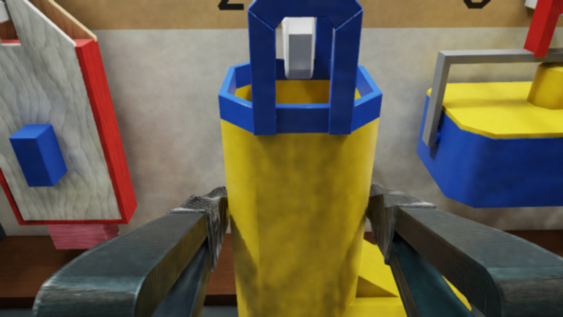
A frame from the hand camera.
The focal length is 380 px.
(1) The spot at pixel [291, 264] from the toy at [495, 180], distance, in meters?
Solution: 0.131 meters
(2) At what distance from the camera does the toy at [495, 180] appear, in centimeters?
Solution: 20.2 centimeters
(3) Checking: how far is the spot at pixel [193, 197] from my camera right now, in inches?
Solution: 5.0 inches
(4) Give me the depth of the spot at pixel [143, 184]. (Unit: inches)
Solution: 11.7 inches
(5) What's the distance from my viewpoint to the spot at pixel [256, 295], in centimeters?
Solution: 14.6 centimeters
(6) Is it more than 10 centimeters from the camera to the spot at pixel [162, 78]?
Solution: yes
